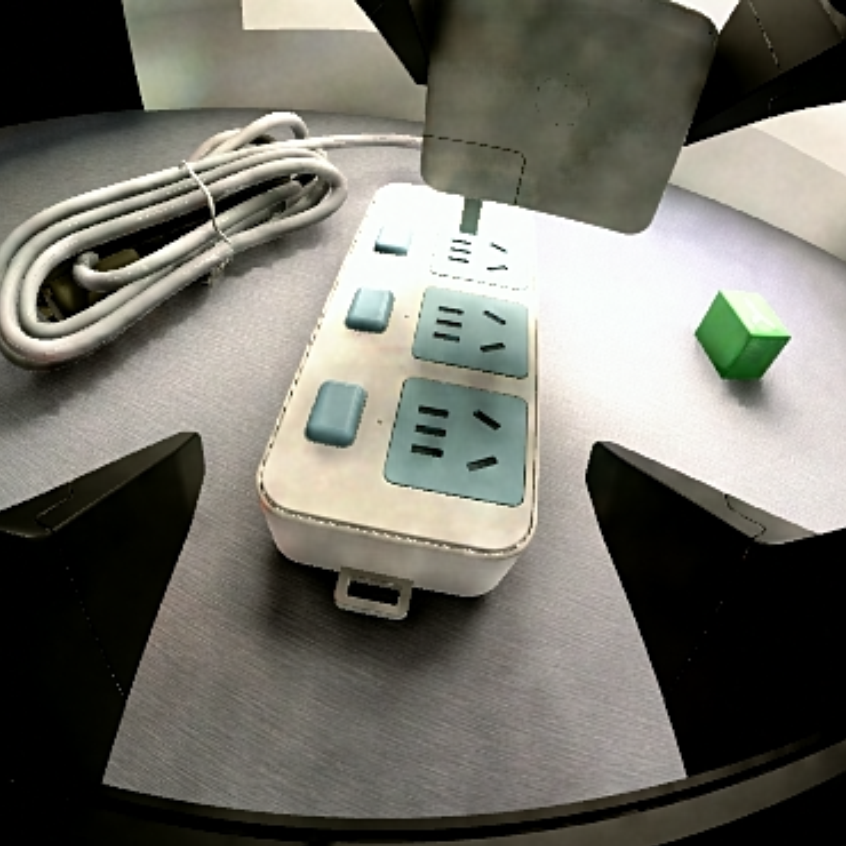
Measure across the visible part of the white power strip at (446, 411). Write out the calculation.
Physical size: about 6.8 cm
Edge pixels: (293, 378), (539, 432)
Size in pixels = sqrt((539 - 293)^2 + (432 - 378)^2) = 252 px
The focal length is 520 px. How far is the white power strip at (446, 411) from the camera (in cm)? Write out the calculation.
Distance = focal length * physical size / size in pixels = 520 * 6.8 / 252 = 14.0 cm
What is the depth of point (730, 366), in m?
0.185
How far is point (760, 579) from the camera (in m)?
0.056
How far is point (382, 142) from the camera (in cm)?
25.8
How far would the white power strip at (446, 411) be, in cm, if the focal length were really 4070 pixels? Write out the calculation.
Distance = focal length * physical size / size in pixels = 4070 * 6.8 / 252 = 109.8 cm
